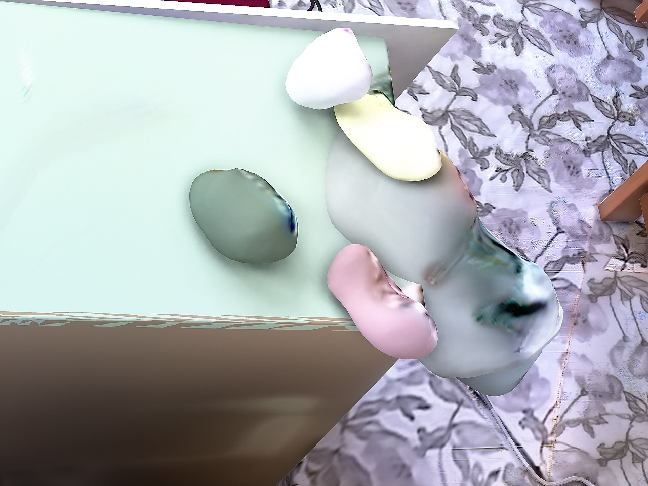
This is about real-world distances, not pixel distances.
Query: Find the distance between the spot at pixel (427,442) and the spot at pixel (95,208). Roughly is fine.
Result: about 62cm
Query: Camera-to-spot at pixel (152,482) range? Roughly is fine.
Result: about 112cm
Query: Range to the spot at pixel (256,135)? Roughly is fine.
Result: about 86cm
